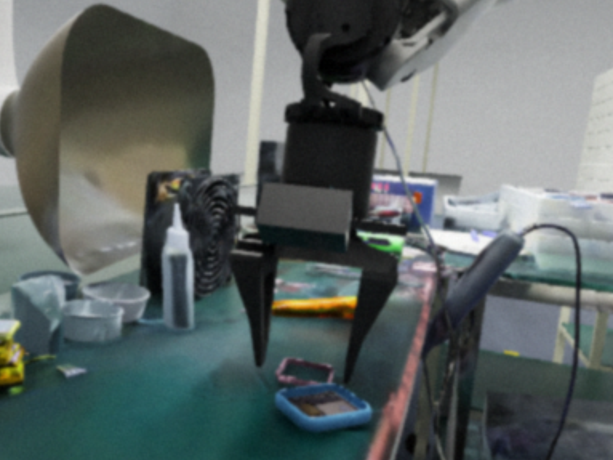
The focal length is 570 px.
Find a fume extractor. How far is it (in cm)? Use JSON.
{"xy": [77, 153], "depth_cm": 70.3}
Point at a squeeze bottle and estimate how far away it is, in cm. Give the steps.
Pixel: (173, 258)
Edges: (177, 248), (177, 329)
Span in pixels = 329 − 248 = 81 px
Real span ≈ 6.4 cm
Distance from the camera = focal length × real span / span in pixels = 570 × 6.4 / 81 = 45.0 cm
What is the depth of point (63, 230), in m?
0.582
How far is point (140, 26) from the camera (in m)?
0.566
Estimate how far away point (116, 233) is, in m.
0.635
